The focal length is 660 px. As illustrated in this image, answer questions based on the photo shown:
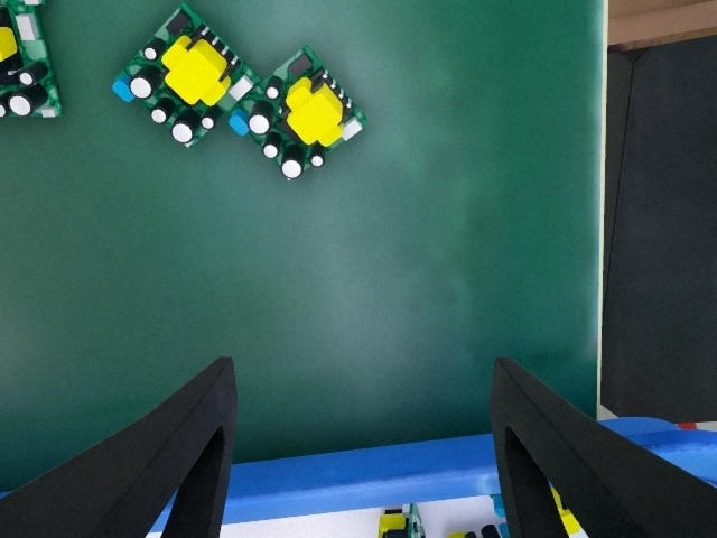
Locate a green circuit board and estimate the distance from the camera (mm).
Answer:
(301, 96), 201 mm

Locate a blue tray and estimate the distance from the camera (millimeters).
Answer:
(250, 493), 272 millimeters

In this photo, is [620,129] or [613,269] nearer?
[620,129]

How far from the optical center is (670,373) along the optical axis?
928mm

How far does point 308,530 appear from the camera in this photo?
0.331 meters

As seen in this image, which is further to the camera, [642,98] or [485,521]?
[642,98]

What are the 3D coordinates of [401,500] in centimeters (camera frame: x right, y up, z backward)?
(1.8, -9.6, -27.2)

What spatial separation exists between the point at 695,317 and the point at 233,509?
0.786 meters

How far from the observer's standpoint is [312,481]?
272 millimetres

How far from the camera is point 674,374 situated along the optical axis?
92.9cm

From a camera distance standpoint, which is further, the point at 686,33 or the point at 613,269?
the point at 613,269

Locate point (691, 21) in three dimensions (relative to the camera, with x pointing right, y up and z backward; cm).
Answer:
(28.9, 21.4, -56.9)

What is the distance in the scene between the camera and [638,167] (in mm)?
766

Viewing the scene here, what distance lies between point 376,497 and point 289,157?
5.70 inches

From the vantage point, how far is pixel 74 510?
7.7cm

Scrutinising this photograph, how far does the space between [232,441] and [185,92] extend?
11.2 centimetres

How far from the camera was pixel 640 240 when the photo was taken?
0.817m

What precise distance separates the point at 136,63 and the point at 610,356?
840 millimetres

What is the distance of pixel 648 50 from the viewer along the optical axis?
2.290 feet
